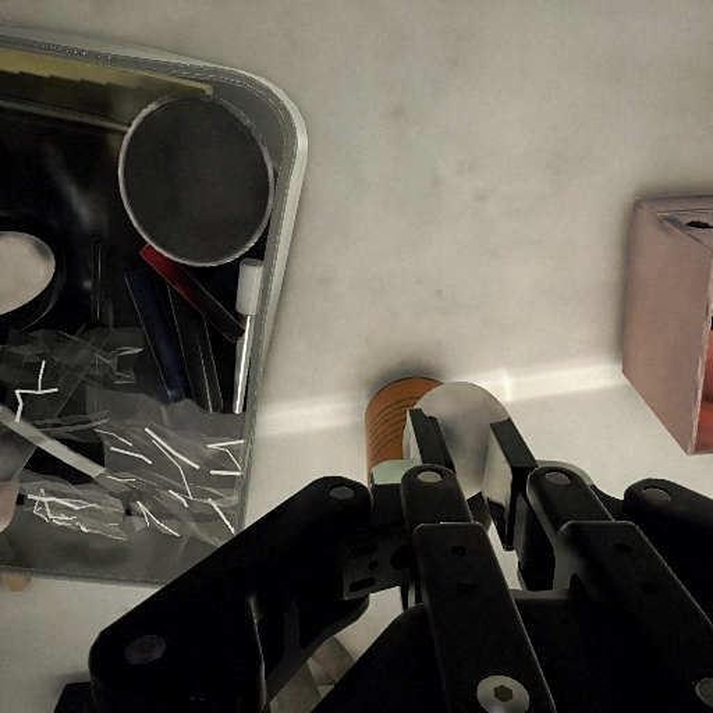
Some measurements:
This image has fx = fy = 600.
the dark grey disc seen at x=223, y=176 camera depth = 8.3 in
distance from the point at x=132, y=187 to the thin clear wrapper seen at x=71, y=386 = 3.3 in
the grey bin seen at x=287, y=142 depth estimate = 7.4 in
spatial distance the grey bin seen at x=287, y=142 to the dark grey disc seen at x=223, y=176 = 1.3 in
